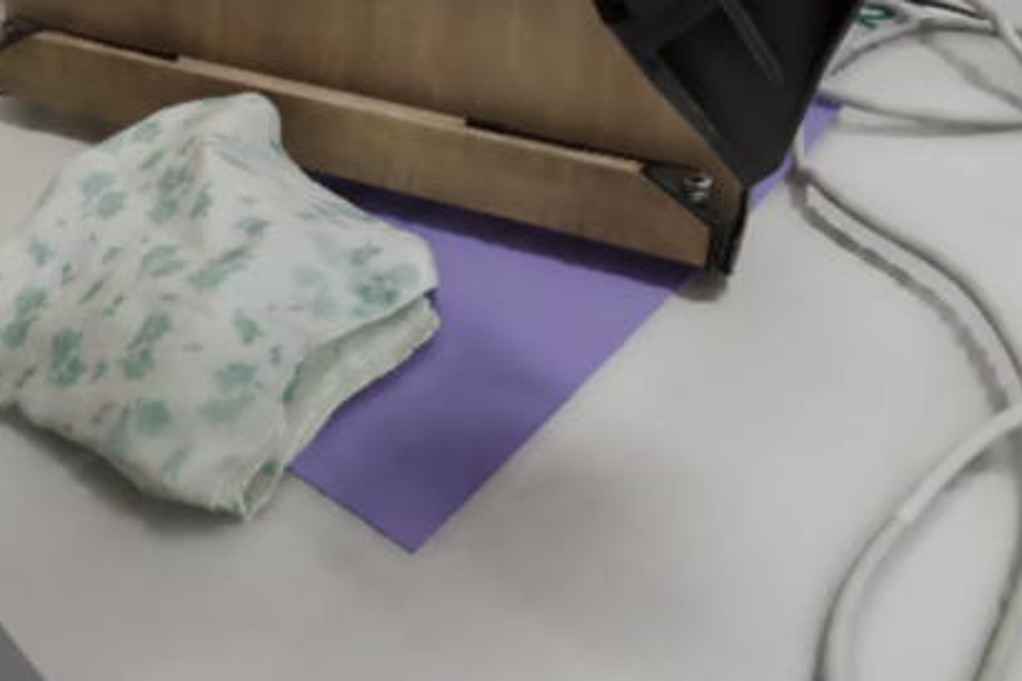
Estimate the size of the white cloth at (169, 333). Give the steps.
Physical span: about 14.2 cm
Edge pixels: (72, 440), (310, 180)
Apparent span = sqrt((310 - 72)^2 + (440 - 180)^2) = 352 px
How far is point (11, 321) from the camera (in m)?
0.398
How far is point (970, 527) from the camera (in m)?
0.353
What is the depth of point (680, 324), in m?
0.426
